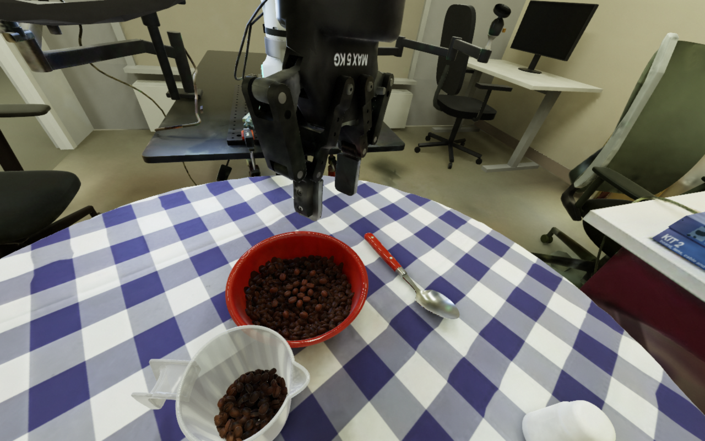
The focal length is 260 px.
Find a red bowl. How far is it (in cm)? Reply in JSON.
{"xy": [237, 280], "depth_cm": 30.0}
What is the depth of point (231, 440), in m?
0.215
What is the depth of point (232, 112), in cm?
70.5
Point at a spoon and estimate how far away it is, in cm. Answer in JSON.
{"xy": [424, 297], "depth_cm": 36.6}
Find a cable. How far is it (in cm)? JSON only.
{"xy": [197, 116], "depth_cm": 61.5}
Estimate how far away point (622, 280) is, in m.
0.568
